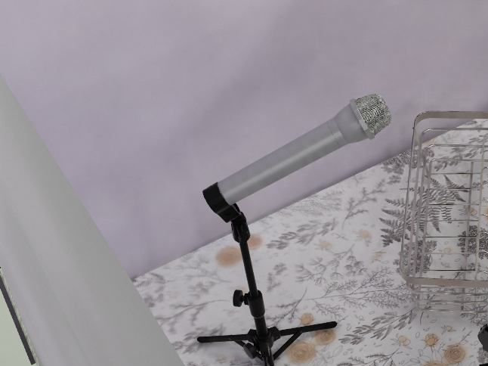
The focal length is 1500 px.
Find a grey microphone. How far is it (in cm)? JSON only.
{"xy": [336, 136], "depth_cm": 169.9}
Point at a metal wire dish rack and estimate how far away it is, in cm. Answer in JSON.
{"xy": [454, 284], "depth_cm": 192.5}
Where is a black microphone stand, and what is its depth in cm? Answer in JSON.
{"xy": [217, 202], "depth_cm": 172.4}
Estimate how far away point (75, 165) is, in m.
1.927
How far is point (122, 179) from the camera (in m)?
1.985
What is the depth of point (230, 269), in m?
2.119
